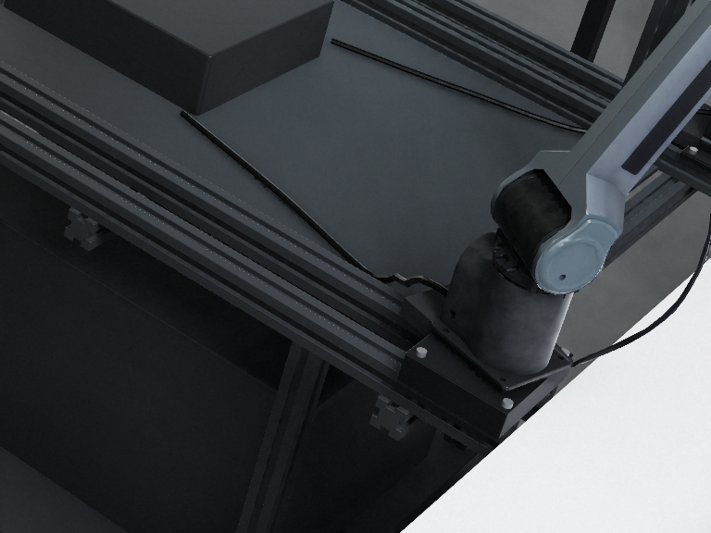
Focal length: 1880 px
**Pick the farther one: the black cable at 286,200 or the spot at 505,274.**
The black cable at 286,200.

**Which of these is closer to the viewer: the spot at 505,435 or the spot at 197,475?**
The spot at 505,435.

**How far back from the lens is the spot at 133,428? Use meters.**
1.98 m.

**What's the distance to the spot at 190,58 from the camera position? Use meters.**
1.85 m.

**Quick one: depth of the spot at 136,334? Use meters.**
1.93 m.

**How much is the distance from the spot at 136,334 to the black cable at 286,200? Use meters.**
0.26 m.

